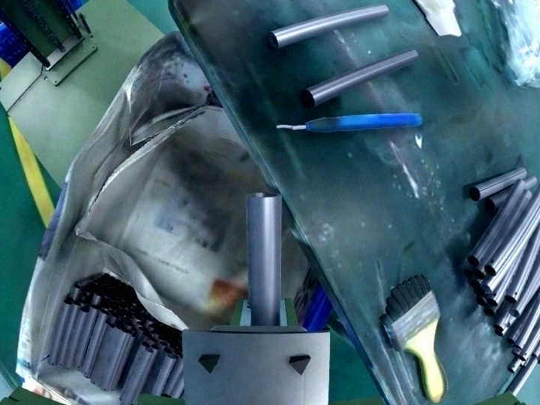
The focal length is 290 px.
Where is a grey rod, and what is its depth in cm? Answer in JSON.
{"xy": [260, 212], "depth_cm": 12.3}
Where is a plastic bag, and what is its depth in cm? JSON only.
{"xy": [512, 30], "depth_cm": 25.8}
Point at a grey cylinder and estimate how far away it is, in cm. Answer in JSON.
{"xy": [387, 67], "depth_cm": 23.5}
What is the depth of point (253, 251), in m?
0.128
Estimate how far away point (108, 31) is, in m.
0.684
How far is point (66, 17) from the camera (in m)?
0.505
